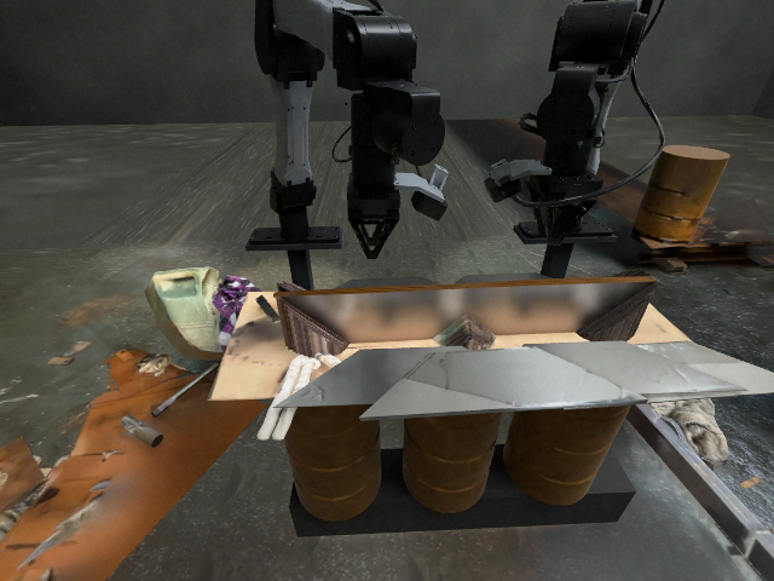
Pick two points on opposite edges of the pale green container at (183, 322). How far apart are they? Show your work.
True size ≈ 26.9 cm
Edges: (180, 268), (186, 356)
Size in the image = √((186 - 180)² + (356 - 268)²) = 88 px
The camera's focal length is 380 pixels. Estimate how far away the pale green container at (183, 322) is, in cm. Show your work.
Distance from the camera = focal length × true size / size in the image = 380 × 26.9 / 88 = 116.2 cm
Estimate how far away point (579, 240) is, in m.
0.86
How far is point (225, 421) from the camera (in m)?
1.05
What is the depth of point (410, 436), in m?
0.69
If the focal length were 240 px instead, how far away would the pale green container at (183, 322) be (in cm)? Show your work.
Distance from the camera = focal length × true size / size in the image = 240 × 26.9 / 88 = 73.4 cm
